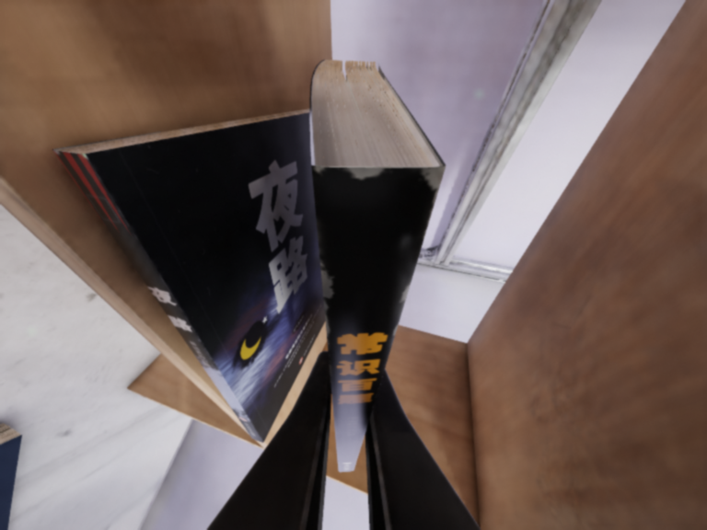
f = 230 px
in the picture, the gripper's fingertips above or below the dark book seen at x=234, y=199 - below
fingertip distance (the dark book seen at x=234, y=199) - 8.6 cm
